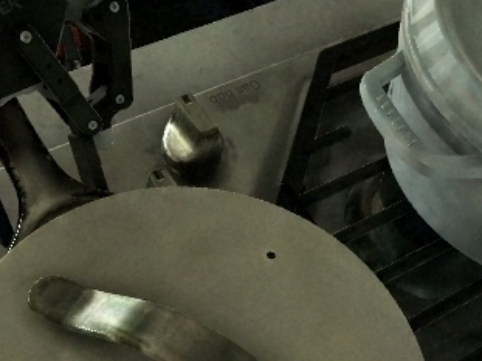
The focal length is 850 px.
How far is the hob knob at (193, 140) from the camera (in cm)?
62.8
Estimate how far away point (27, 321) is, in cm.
35.6
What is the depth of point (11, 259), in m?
0.375
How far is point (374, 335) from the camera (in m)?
0.368
